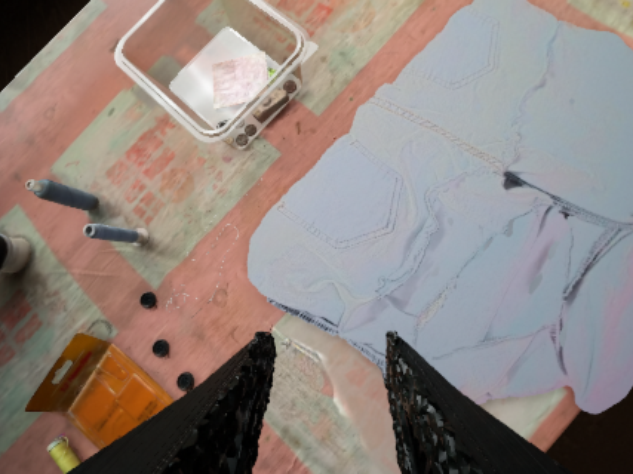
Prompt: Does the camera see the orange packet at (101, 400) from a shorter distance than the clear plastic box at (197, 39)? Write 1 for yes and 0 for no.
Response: 1

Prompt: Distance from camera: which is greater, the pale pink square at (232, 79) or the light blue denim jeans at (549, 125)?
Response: The pale pink square.

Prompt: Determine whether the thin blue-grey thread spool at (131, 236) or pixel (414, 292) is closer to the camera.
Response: Pixel (414, 292).

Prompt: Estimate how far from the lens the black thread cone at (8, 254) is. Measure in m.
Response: 0.352 m.

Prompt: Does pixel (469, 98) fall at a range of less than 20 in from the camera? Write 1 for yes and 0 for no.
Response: 1

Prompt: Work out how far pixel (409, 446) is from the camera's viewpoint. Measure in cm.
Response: 6.9 cm.

